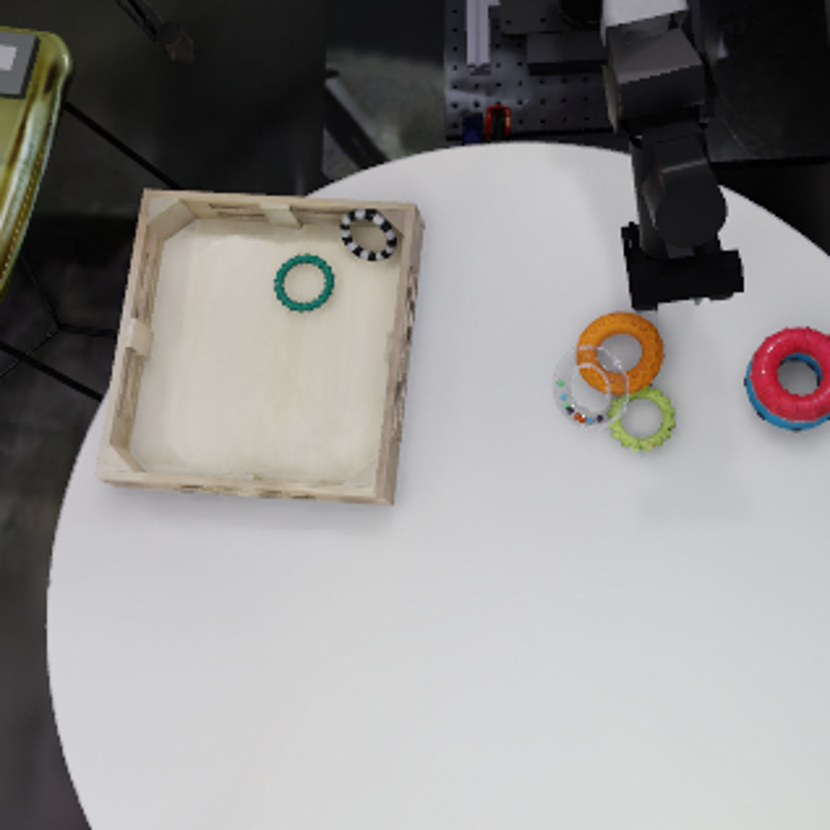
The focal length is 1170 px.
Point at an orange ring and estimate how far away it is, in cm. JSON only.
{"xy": [643, 335], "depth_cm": 115.9}
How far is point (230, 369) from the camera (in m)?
1.20
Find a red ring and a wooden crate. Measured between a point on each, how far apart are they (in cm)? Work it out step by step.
Red ring: at (768, 379), depth ≈ 111.8 cm
Wooden crate: at (314, 413), depth ≈ 118.3 cm
Gap in the image plane ≈ 44.7 cm
Depth gap = 118.3 − 111.8 = 6.5 cm
Straight-line distance = √(gap in the image plane² + depth gap²) = √(44.7² + 6.5²) = 45.2 cm
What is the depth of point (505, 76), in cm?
137.7
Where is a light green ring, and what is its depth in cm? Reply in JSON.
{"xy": [627, 439], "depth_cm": 115.2}
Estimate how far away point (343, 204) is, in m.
1.18
